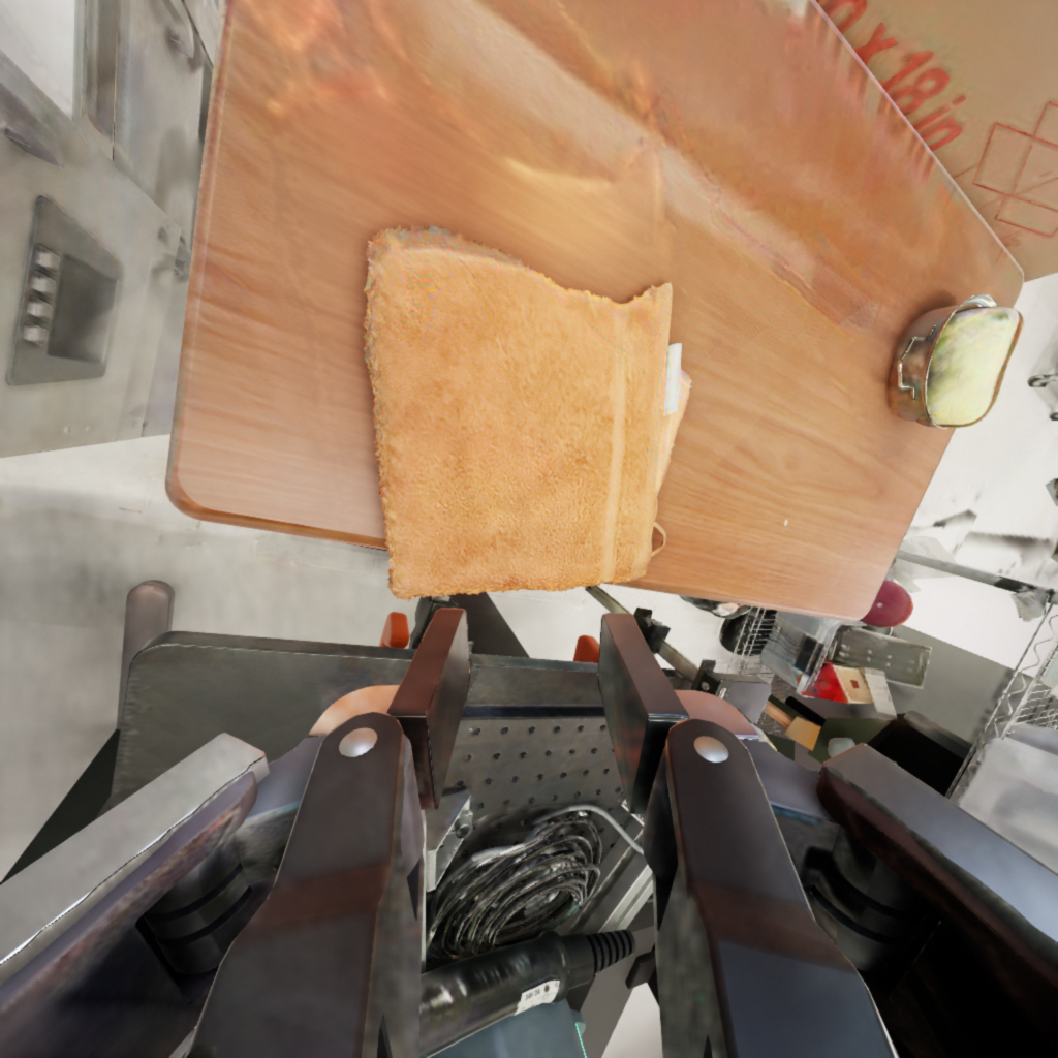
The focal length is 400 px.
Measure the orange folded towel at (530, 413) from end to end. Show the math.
Physical span ≈ 18.1 cm
Edges: (519, 259), (543, 589)
Apparent span = √((543 - 519)² + (589 - 259)²) = 331 px
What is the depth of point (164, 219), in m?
0.43
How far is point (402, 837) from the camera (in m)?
0.06
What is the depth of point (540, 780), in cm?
36.1
